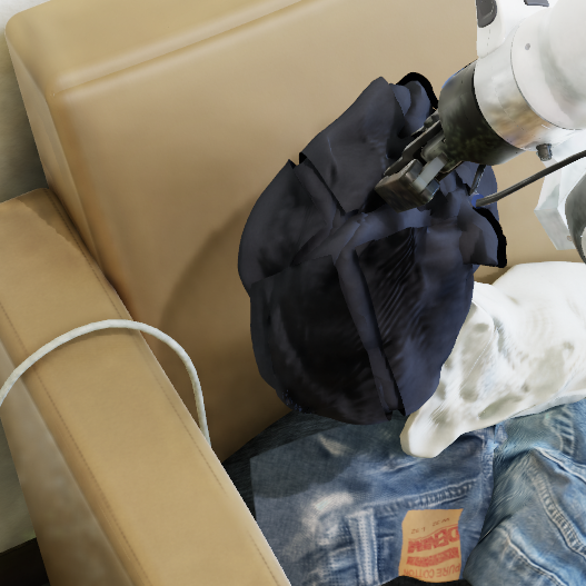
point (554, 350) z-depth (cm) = 173
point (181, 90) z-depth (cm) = 164
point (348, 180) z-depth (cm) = 148
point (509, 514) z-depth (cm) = 167
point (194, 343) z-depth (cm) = 175
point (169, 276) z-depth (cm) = 171
